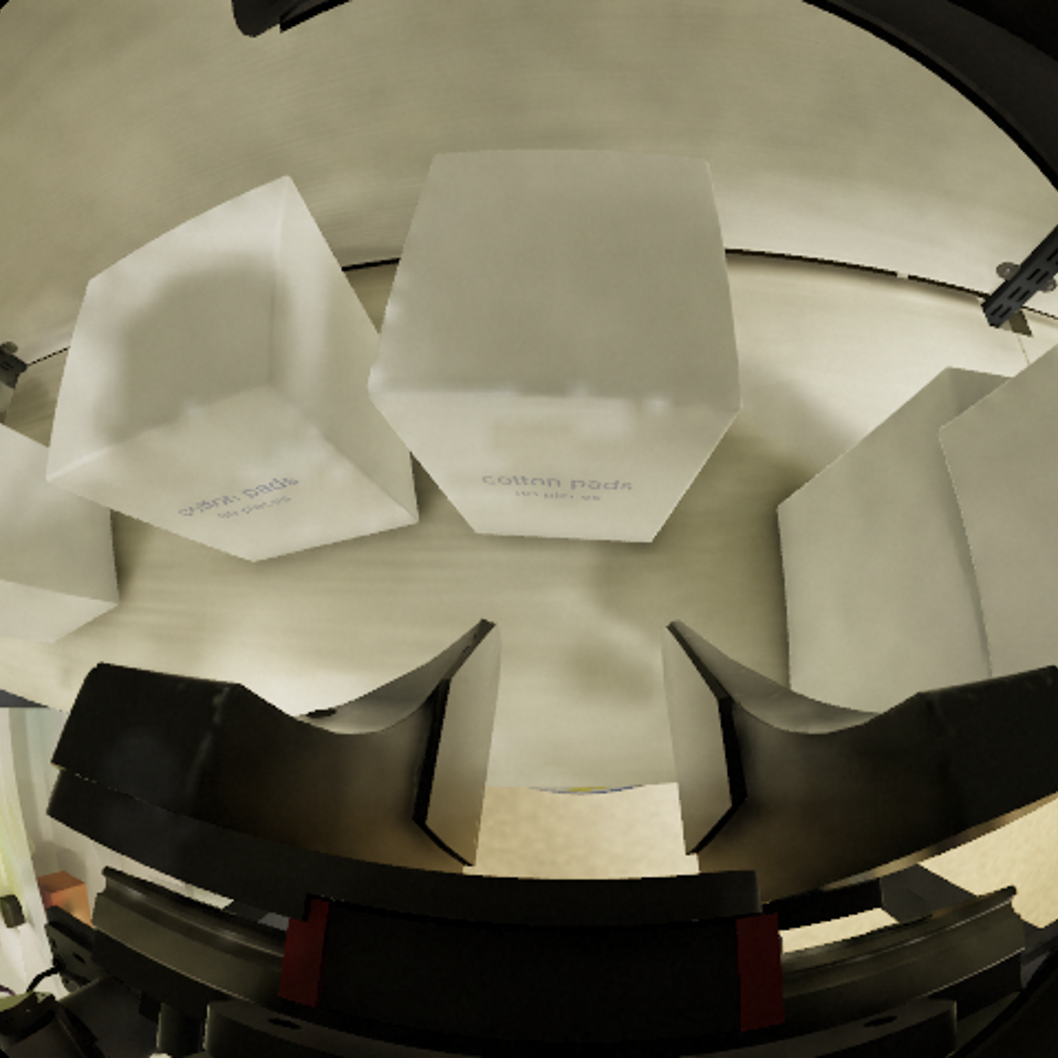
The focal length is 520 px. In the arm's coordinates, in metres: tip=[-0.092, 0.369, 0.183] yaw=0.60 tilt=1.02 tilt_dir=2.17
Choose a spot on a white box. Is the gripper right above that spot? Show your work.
White box: pixel (525, 389)
Going straight down, the gripper lands at: (577, 631)
Offset right in the picture ≈ -0.012 m
Offset up in the picture ≈ 0.046 m
Picture right, in the arm's axes = (cos(yaw), sin(yaw)) = (cos(0.60), sin(0.60)) = (0.825, 0.565)
Picture up, in the arm's axes = (-sin(yaw), cos(yaw)) = (-0.565, 0.825)
Move = offset right · picture right + offset up · picture up = -0.012 · (0.825, 0.565) + 0.046 · (-0.565, 0.825) = (-0.036, 0.031) m
Target = tip + move = (-0.092, 0.369) + (-0.036, 0.031) = (-0.128, 0.400) m
Length of the move = √((-0.036)² + 0.031²) = 0.048 m
Lined up (within 0.02 m)? 0.048 ≥ 0.02, so no
